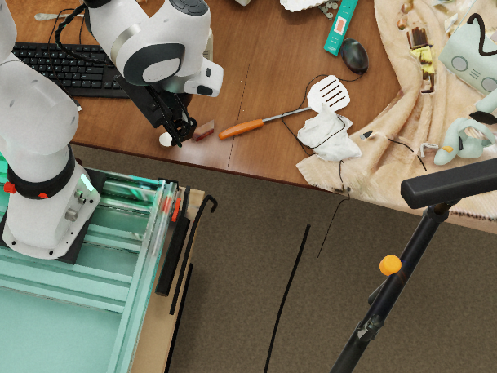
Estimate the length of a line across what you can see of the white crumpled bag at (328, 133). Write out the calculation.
Real size ≈ 13.0 cm
Edges: (310, 118), (355, 156)
Apparent size = √((355 − 310)² + (156 − 118)²) = 59 px
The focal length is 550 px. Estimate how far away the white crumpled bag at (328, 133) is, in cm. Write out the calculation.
Depth = focal length × real size ÷ apparent size = 550 × 13.0 ÷ 59 = 121.2 cm
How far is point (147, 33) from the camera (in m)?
0.891
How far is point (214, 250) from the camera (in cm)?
192.6
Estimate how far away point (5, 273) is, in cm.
110.8
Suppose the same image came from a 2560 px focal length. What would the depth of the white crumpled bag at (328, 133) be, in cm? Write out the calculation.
Depth = focal length × real size ÷ apparent size = 2560 × 13.0 ÷ 59 = 564.1 cm
